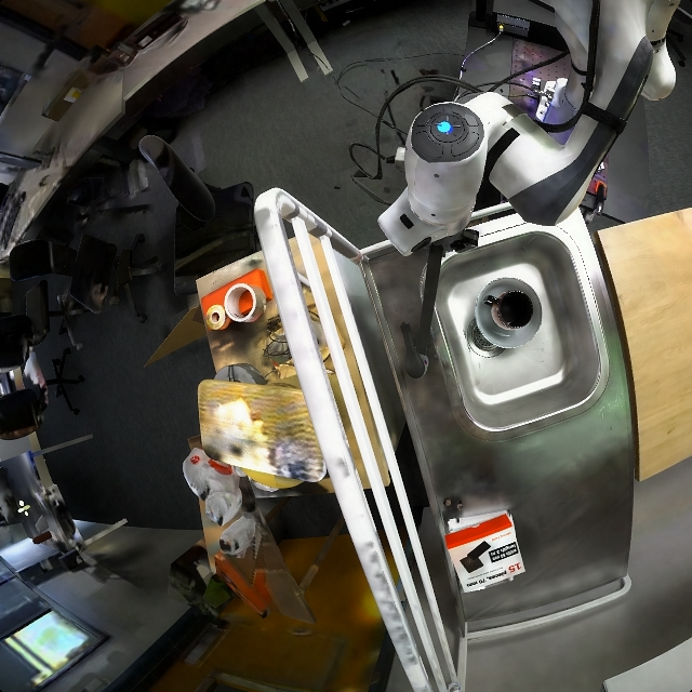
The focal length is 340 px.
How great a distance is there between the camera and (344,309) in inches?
18.66

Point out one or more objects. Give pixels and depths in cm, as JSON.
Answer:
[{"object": "yellow round container", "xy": [261, 478], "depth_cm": 54.3}, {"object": "faucet", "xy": [436, 251], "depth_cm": 57.8}, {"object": "chair", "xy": [105, 262], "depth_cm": 164.8}]

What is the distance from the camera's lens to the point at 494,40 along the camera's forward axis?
0.661 m

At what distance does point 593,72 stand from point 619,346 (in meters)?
0.651

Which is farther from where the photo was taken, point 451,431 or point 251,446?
point 451,431

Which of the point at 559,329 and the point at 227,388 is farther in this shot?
the point at 559,329

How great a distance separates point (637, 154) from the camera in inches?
23.11

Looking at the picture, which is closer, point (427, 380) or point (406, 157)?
point (406, 157)

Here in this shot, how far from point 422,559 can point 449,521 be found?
0.311 metres

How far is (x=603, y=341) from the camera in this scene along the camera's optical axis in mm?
612

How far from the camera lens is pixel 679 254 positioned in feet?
1.716

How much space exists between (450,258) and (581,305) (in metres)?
0.335

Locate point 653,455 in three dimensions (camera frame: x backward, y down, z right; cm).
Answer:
(-57.5, 28.3, 79.2)

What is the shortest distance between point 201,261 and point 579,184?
1.484 meters

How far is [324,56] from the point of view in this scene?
1.608m

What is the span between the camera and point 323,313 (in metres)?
0.378

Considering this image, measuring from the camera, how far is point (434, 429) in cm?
74.2

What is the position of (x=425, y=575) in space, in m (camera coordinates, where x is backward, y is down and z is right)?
(-0.467, 0.389, 0.135)
